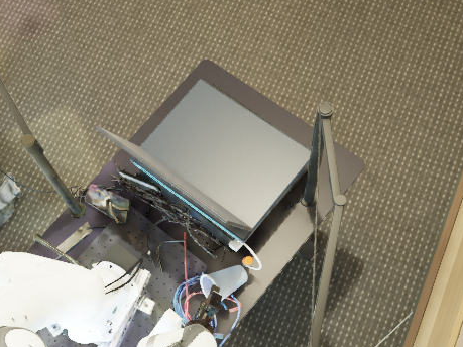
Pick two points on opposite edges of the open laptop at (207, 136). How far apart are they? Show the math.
Physical size ≈ 31.2 cm
Edge pixels: (169, 189), (234, 101)
Size in pixels = √((234 - 169)² + (189 - 101)²) = 109 px
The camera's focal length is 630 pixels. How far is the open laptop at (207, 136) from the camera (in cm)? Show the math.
Distance = focal length × physical size / size in pixels = 630 × 31.2 / 109 = 180.3 cm
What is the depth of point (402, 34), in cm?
271.2
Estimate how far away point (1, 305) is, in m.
1.129
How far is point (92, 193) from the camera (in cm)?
182.8
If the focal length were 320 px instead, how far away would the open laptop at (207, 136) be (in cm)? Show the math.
Distance = focal length × physical size / size in pixels = 320 × 31.2 / 109 = 91.6 cm
